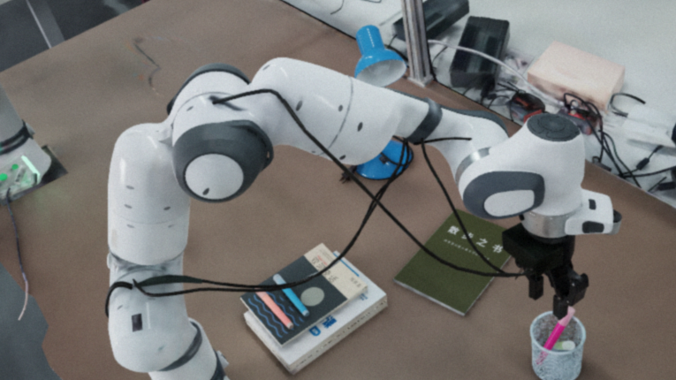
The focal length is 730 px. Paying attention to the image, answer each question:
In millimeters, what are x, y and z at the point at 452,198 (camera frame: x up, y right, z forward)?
(-19, 263, 1668)

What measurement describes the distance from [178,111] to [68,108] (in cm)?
150.4

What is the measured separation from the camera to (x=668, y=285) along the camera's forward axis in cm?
138.7

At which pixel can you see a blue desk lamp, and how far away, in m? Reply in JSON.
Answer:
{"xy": [381, 64], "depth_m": 1.533}

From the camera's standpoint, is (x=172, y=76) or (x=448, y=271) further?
(x=172, y=76)

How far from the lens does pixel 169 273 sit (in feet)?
3.594

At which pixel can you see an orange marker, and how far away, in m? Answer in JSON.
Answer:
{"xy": [283, 315], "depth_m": 1.419}

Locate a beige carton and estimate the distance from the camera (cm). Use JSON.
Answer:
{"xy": [580, 72], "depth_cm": 186.7}

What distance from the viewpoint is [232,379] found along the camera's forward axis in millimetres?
1403

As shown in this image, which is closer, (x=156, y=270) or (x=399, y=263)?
(x=156, y=270)

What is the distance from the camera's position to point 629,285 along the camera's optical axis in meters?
1.403

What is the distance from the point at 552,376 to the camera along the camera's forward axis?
1.260 metres

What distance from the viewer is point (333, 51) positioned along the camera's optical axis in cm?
224.0

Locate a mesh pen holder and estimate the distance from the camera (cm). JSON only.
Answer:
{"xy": [563, 370], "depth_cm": 124.4}

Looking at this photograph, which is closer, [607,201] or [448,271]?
[607,201]

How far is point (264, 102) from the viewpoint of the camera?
0.878 m

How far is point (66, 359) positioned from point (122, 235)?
26.40 inches

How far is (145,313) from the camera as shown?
40.15 inches

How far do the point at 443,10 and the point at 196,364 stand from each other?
1.466m

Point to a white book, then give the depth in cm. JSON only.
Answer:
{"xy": [325, 326], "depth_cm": 141.6}

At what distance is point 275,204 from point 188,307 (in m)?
0.340

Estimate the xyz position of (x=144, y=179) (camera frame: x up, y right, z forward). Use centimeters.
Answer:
(1.3, -24.5, 92.0)
